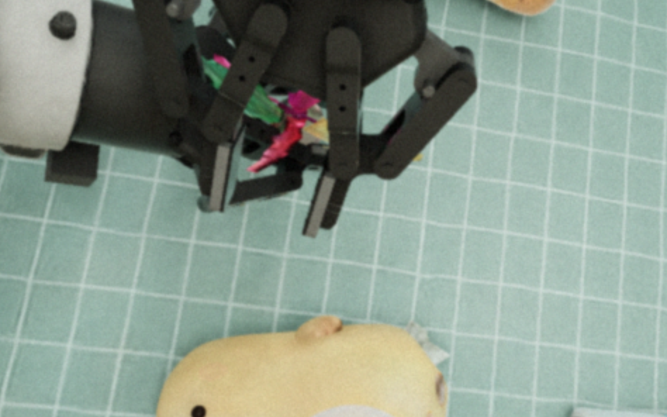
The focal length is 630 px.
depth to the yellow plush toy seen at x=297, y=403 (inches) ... 17
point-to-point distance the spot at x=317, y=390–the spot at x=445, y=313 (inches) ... 6
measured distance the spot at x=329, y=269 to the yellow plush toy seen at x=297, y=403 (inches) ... 5
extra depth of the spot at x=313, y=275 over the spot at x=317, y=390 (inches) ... 4
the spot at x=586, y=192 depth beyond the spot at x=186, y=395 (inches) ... 6
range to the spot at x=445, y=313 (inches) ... 21
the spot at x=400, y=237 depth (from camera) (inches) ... 22
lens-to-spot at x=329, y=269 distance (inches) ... 21
